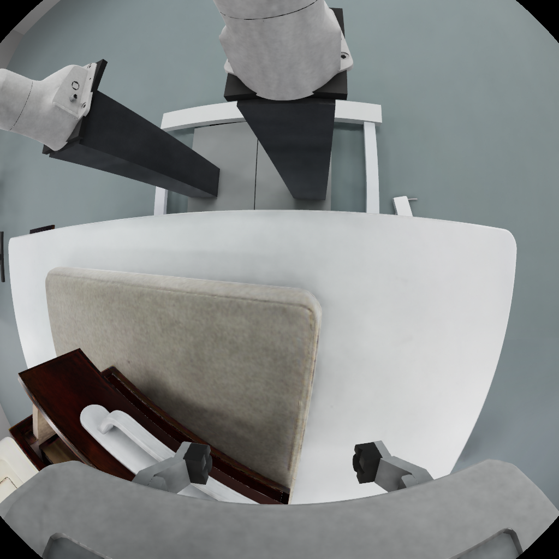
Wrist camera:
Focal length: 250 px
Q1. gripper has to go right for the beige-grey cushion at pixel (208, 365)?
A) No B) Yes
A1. A)

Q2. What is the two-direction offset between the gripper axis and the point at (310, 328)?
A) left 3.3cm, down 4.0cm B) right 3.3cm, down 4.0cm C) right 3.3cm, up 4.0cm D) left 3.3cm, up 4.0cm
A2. C)

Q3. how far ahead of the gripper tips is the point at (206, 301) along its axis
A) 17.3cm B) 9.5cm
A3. A)

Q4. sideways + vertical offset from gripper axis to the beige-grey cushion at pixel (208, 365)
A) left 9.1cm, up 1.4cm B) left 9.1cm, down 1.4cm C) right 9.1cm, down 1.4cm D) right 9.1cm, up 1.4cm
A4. B)

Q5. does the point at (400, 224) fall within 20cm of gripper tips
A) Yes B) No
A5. B)

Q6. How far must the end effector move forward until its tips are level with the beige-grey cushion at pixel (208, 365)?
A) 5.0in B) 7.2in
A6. B)

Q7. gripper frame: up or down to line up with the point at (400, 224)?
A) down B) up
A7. B)

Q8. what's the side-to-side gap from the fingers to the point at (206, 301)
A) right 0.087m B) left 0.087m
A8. B)

